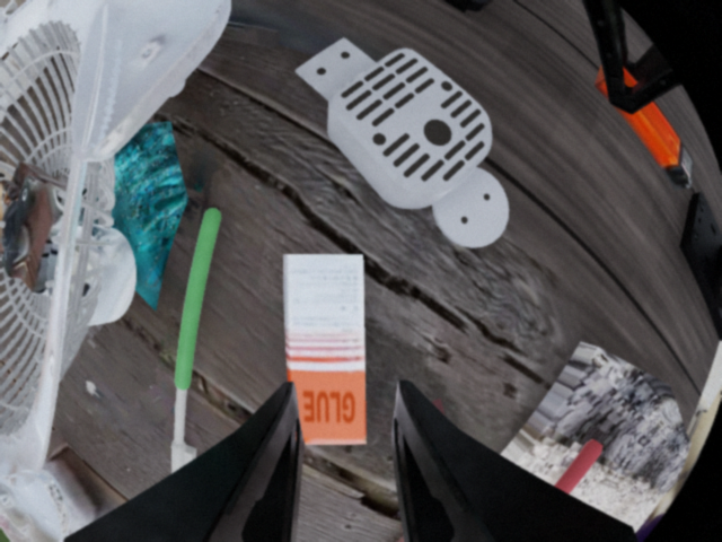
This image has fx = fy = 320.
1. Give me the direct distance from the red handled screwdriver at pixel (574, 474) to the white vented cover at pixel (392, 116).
24.8 centimeters.
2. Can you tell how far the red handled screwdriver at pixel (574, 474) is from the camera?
15.0 centimeters.
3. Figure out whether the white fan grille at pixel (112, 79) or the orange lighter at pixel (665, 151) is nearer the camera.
The white fan grille.
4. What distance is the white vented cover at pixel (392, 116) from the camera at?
13.3 centimeters.
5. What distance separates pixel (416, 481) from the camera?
7.5 centimeters.
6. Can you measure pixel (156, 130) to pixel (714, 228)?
48.8 centimeters.
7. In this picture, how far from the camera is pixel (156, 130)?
14.9 centimeters.
